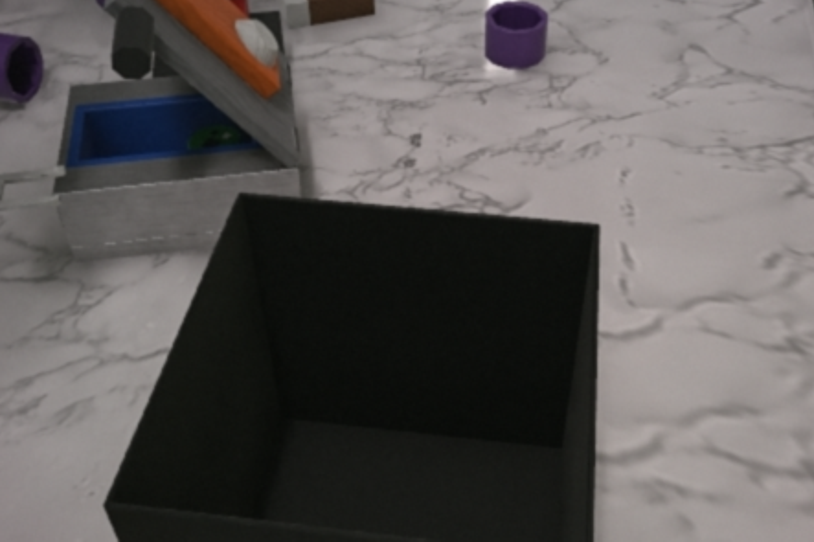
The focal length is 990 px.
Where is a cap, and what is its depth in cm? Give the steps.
Position in the image: (517, 22)
Edge pixels: (485, 34), (547, 34)
Size in the image = 547 - 485 = 62 px
Physical size ≈ 4.4 cm
Distance = focal length * physical size / size in the image = 990 * 4.4 / 62 = 70.3 cm
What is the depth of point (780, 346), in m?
0.522
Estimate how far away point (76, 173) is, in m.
0.540
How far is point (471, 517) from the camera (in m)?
0.444
